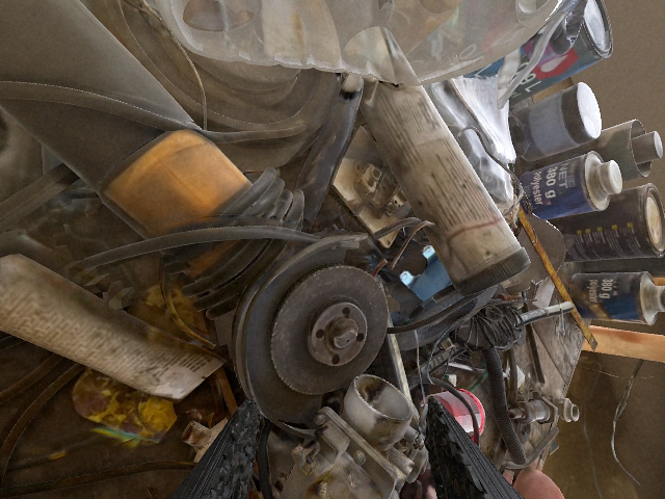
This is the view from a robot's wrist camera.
<question>Going by depth from the camera, is the long beige cylinder at (x=406, y=146) the nearer one relative to the capped blue resin can at (x=583, y=189)? Write 1 for yes and 0 for no.</question>
<answer>1</answer>
<question>please estimate depth for the point at (x=331, y=356)
Measure in centimeters. Use a full sentence.</question>
<answer>In this image, the depth of the point at (x=331, y=356) is roughly 18.0cm.</answer>
<question>Measured from the camera, is the point at (x=244, y=341) farther than the point at (x=246, y=119)? Write 1 for yes and 0 for no.</question>
<answer>0</answer>
<question>Is the point at (x=301, y=349) less than 11cm from the camera? Write 1 for yes and 0 for no.</question>
<answer>0</answer>
<question>At what distance from the camera does the point at (x=150, y=23) appear in centimeters? Use a full sentence.</question>
<answer>The z-distance from the camera to the point at (x=150, y=23) is 20.0cm.</answer>
<question>How far from the camera would you say the point at (x=132, y=312) is in centimeters? Use a full sentence.</question>
<answer>Seen from the camera, the point at (x=132, y=312) lies at a depth of 20.4cm.</answer>
<question>Tell me the distance from the camera to the point at (x=482, y=243). Measure in centimeters. Use a full sentence.</question>
<answer>The distance from the camera to the point at (x=482, y=243) is 20.1cm.</answer>
